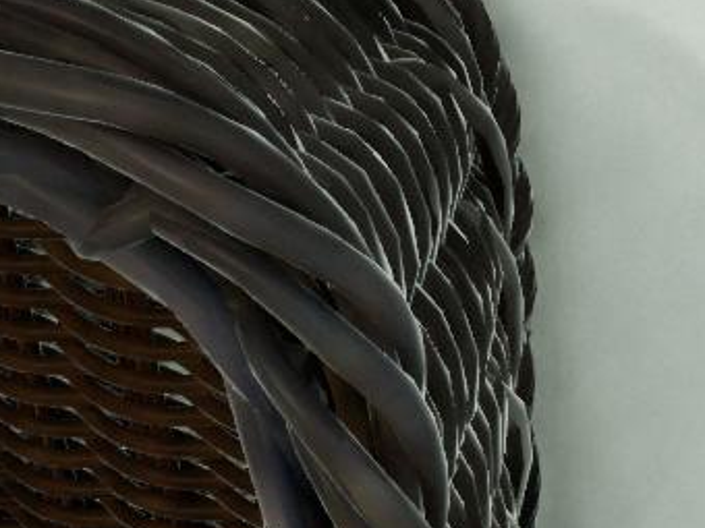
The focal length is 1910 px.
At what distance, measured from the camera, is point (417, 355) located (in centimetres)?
13.9

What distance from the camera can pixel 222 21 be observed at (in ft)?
0.57

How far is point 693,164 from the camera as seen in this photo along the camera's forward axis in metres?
0.23

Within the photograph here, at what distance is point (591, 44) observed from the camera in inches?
8.93

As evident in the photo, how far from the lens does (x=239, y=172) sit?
13.1cm

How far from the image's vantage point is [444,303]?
0.19 meters

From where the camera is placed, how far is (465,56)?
0.697ft

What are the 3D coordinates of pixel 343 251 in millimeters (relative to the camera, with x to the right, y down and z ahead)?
(-1, -1, 131)

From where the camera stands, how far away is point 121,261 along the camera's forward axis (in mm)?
137

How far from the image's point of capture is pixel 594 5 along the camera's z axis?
0.735 ft
